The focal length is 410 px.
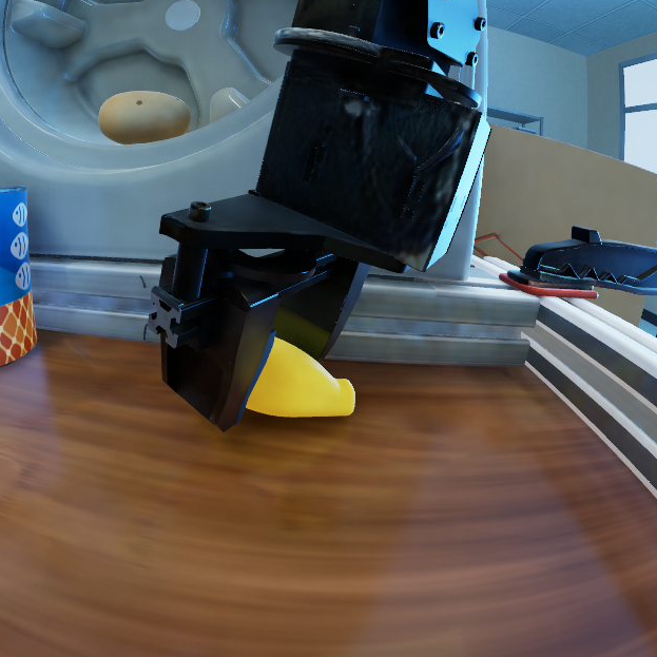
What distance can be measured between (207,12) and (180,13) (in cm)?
2.1

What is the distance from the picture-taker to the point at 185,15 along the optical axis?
22.6cm

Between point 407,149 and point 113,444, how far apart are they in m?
0.121

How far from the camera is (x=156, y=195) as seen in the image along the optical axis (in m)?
0.172

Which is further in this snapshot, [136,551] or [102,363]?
[102,363]

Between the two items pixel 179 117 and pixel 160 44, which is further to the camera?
pixel 160 44

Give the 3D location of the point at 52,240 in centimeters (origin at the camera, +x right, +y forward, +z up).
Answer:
(-14.6, 17.6, 4.5)

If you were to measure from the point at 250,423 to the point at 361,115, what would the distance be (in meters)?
0.106

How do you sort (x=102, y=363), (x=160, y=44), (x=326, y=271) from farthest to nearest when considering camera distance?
(x=160, y=44)
(x=102, y=363)
(x=326, y=271)

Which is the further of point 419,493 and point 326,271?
point 326,271

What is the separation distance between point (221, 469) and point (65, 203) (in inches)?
6.21

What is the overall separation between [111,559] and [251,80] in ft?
0.964

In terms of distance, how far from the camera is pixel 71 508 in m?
0.085

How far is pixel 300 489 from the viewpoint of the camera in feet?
0.365

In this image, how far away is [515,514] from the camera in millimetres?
105

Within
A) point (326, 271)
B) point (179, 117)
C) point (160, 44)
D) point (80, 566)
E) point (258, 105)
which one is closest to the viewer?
point (80, 566)

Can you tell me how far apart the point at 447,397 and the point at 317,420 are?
0.201ft

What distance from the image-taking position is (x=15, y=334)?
0.477 ft

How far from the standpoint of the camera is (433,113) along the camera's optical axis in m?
0.077

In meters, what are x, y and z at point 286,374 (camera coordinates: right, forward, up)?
(-0.014, 0.133, -0.015)

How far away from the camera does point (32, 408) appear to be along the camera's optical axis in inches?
4.74

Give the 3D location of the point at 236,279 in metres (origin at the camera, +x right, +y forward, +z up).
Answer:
(-0.020, 0.088, 0.011)

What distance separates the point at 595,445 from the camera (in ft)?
0.451
